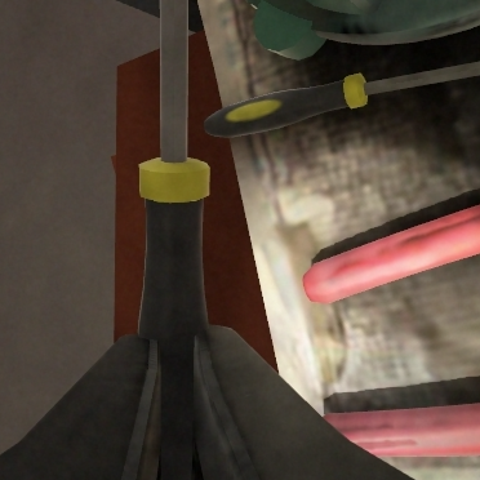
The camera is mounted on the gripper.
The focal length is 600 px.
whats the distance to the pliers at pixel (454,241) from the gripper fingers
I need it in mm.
Approximately 84 millimetres.
